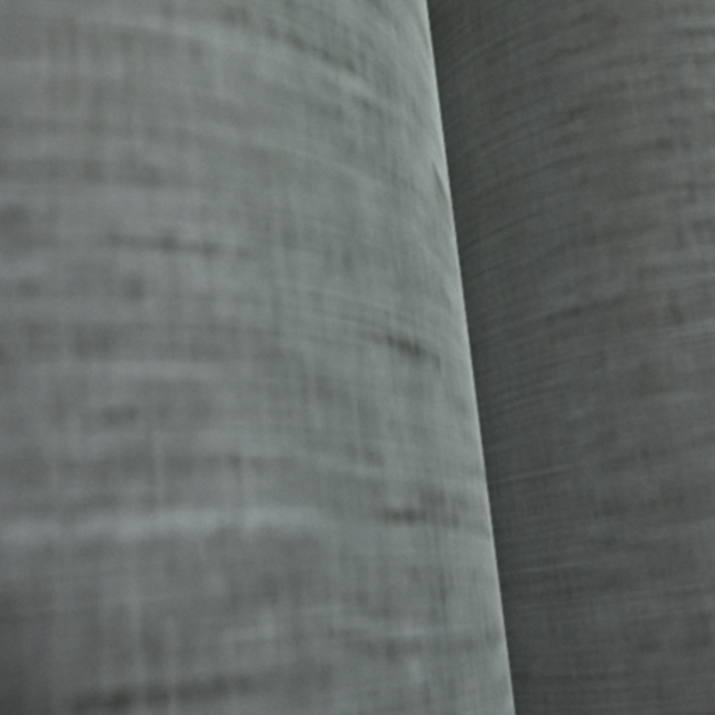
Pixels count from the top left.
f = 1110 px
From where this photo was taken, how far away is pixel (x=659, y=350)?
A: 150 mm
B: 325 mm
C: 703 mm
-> A
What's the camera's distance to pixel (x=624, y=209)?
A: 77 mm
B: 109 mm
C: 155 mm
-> C
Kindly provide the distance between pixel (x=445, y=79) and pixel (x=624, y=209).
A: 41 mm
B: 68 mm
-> A
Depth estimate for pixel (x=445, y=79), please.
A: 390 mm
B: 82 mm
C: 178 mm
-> C
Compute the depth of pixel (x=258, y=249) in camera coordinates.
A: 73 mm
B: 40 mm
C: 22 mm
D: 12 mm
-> A
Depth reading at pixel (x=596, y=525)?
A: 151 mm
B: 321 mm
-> A
